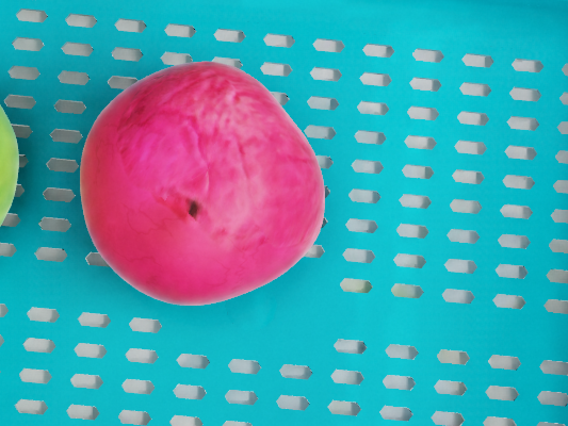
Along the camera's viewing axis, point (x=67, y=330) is 17 inches out.
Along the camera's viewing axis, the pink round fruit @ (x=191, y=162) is 15 inches out.
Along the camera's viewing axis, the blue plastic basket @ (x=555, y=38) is 18 inches out.
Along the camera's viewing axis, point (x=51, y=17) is 18 inches out.
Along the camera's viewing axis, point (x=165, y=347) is 17 inches out.
